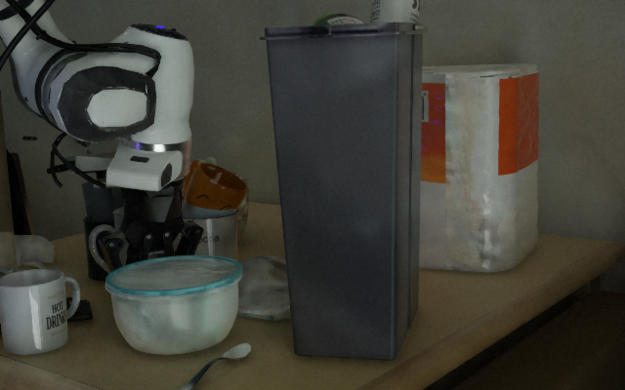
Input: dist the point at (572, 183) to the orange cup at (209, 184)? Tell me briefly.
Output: About 62 cm, straight-line.
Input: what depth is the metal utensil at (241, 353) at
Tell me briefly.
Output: 96 cm from the camera.
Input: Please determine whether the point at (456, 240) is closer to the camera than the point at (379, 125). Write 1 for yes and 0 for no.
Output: 0
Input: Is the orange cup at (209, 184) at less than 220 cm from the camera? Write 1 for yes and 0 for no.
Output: 1
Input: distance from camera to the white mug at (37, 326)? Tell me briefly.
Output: Somewhere near 99 cm.
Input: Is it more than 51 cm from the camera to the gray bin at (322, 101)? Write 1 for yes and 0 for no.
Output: 1
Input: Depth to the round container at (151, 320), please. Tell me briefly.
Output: Estimated at 94 cm.
